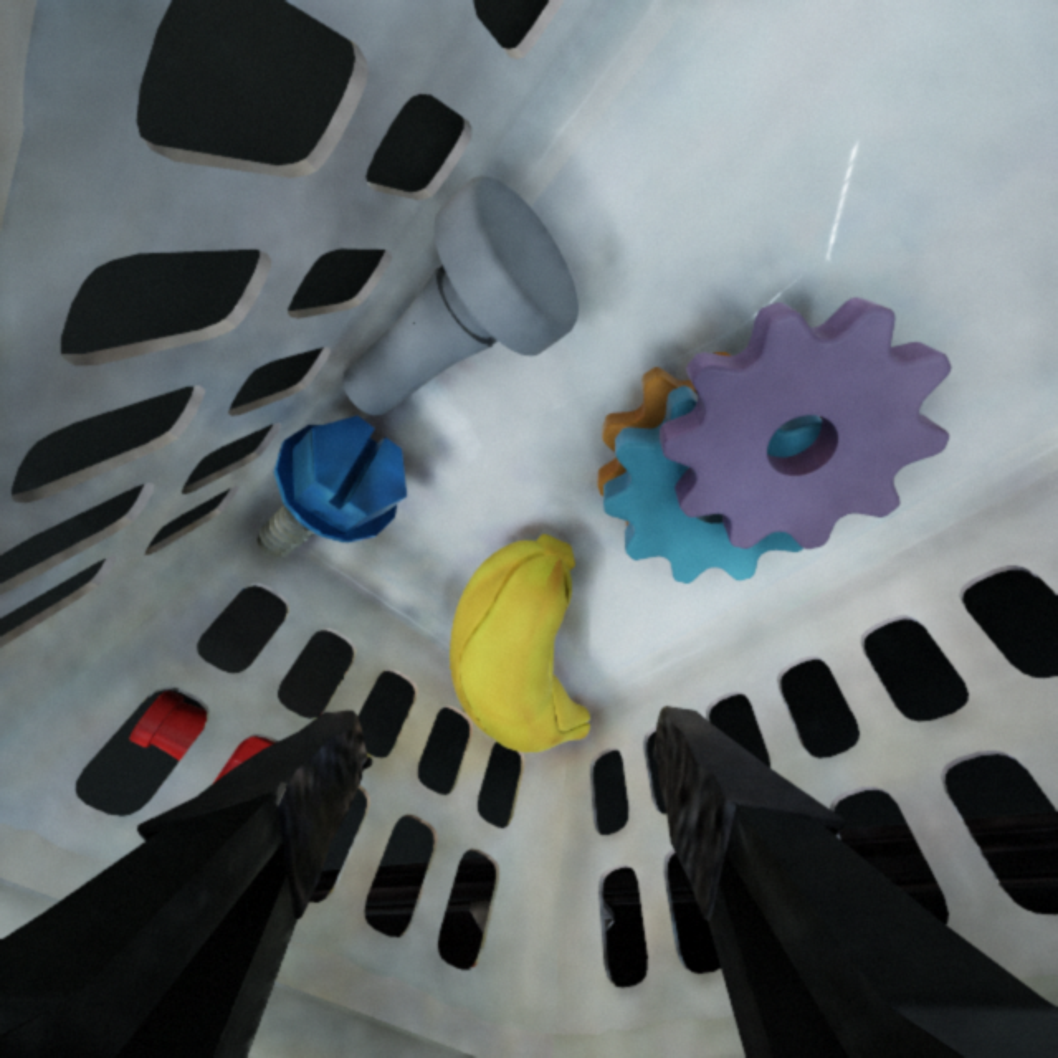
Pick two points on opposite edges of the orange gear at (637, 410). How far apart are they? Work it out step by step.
Physical size ≈ 2.2 cm
Endpoints: (603, 439), (677, 378)
Size in pixels = √((677 - 603)² + (439 - 378)²) = 96 px
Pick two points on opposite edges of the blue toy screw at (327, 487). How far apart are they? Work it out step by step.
Physical size ≈ 2.9 cm
Endpoints: (314, 425), (339, 542)
Size in pixels = √((339 - 314)² + (542 - 425)²) = 120 px
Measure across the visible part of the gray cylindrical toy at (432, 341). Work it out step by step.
Physical size ≈ 5.9 cm
Endpoints: (363, 411), (546, 228)
Size in pixels = √((546 - 363)² + (411 - 228)²) = 259 px
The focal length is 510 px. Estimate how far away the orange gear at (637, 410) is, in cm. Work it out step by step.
Depth = focal length × physical size / size in pixels = 510 × 2.2 / 96 = 11.7 cm
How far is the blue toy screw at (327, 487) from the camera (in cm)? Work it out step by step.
Depth = focal length × physical size / size in pixels = 510 × 2.9 / 120 = 12.3 cm
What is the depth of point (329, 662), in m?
0.213
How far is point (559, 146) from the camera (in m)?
0.103
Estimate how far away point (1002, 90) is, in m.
0.090
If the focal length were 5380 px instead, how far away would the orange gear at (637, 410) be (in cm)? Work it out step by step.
Depth = focal length × physical size / size in pixels = 5380 × 2.2 / 96 = 123.3 cm
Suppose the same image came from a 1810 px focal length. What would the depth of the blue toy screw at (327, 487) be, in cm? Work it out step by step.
Depth = focal length × physical size / size in pixels = 1810 × 2.9 / 120 = 43.7 cm
